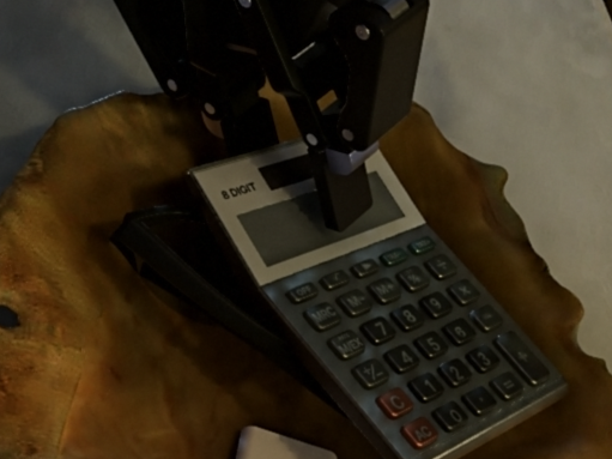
Comparing how far the spot at pixel (x=609, y=149) and the spot at pixel (x=36, y=379) are from the camera, the nearer is the spot at pixel (x=36, y=379).
The camera depth at the silver calculator at (x=452, y=379) is 59.3 cm.
Seen from the camera, the spot at pixel (x=143, y=102) lies at a depth of 63.4 cm.
The range from the camera to the spot at pixel (x=157, y=136) is 63.8 cm.
The distance from the silver calculator at (x=452, y=379) to the spot at pixel (x=603, y=396) is 7.0 cm.
From the spot at pixel (x=157, y=136) to the spot at pixel (x=36, y=379) it is 11.5 cm.
The range from the camera to the spot at pixel (x=472, y=318) is 62.4 cm.
The spot at pixel (x=603, y=396) sits 62.5 cm from the camera.
